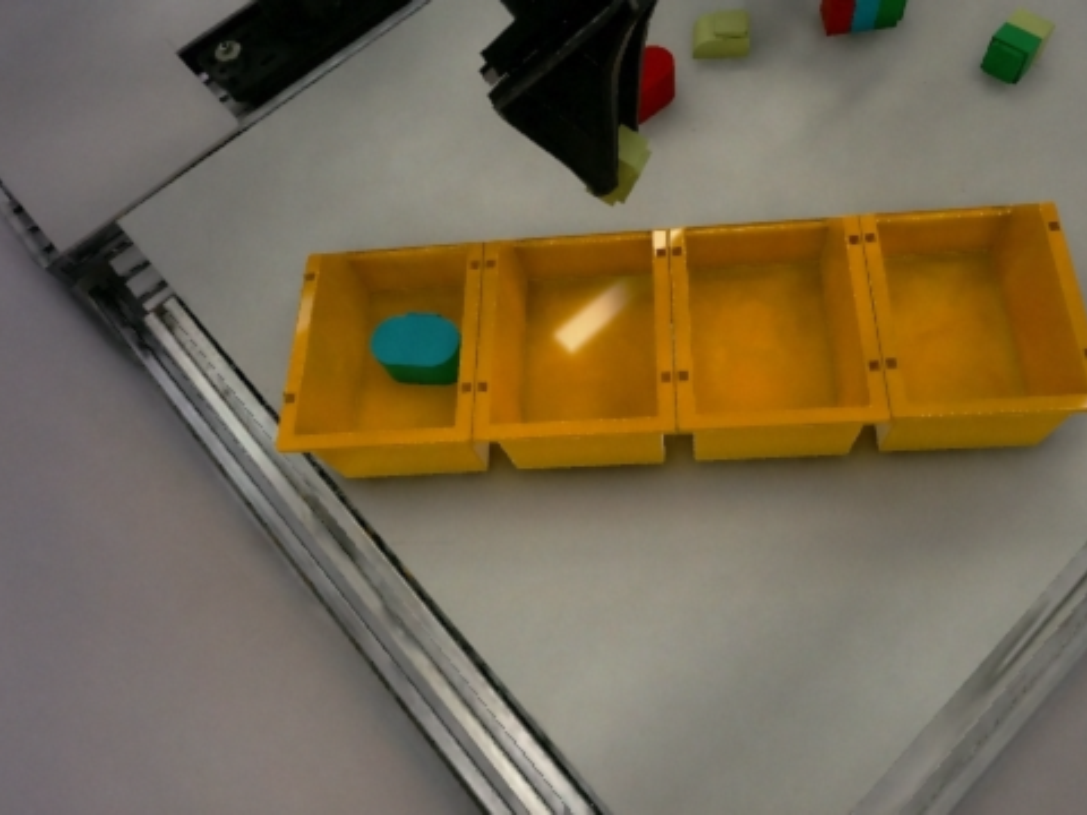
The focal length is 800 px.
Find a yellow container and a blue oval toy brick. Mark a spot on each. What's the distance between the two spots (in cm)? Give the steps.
Yellow container: pixel (798, 370), depth ~ 55.2 cm
Blue oval toy brick: pixel (420, 361), depth ~ 54.7 cm
Difference across the image ~ 26.0 cm
Depth difference = 55.2 - 54.7 = 0.5 cm
Distance = sqrt(difference across the image**2 + depth difference**2) = sqrt(26.0**2 + 0.5**2) = 26.0 cm
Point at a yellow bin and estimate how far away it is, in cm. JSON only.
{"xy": [324, 406], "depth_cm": 52.6}
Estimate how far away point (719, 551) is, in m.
0.509
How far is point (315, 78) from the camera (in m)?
0.722
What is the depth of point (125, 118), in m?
0.712
